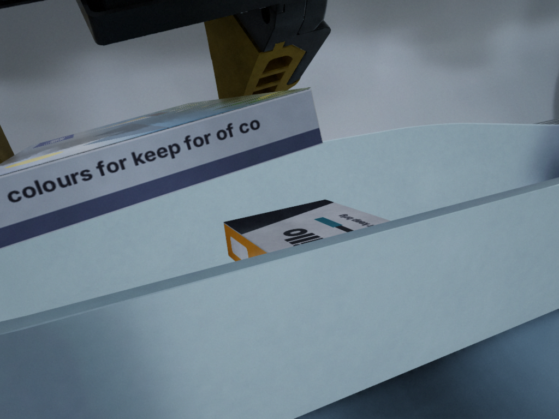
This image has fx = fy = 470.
1. How far from the camera would you say point (423, 199) is? Spell it out.
three hundred fifty-nine millimetres
2. How far from the camera would you say point (260, 327) is? Spell it out.
one hundred twenty-six millimetres
3. How far from the camera would you say point (315, 323) is? Spell it out.
one hundred thirty-five millimetres
